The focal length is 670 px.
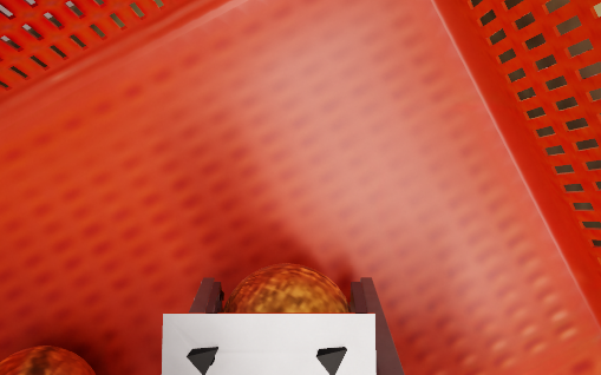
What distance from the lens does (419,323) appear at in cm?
24.4

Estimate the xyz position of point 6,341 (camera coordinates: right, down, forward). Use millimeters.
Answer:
(-107, 56, 246)

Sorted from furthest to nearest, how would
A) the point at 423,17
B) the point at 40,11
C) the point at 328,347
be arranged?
the point at 423,17 > the point at 40,11 > the point at 328,347

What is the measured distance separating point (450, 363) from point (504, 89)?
0.330ft

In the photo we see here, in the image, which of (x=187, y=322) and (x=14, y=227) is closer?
(x=187, y=322)

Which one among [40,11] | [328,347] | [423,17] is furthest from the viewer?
[423,17]

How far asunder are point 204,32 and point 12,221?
9.7cm

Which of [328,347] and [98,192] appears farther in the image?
[98,192]

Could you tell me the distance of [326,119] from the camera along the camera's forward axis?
240mm

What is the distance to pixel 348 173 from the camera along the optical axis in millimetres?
241

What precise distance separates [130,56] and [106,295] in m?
0.087

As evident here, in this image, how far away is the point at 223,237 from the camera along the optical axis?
0.797 ft

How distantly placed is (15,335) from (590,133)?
0.684ft

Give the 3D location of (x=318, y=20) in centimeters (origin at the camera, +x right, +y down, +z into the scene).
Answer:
(0.6, -5.9, 23.9)

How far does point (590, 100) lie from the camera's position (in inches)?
7.73

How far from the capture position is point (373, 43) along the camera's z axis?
239mm

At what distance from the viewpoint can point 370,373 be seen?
0.085 metres

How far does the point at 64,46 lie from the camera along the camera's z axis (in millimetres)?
224

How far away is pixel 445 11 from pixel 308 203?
8.3 cm

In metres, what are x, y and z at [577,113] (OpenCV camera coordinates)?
(0.084, -0.022, 0.204)

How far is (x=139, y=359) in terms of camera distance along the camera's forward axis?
246 mm

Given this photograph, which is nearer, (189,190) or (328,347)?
(328,347)

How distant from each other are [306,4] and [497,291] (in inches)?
4.89
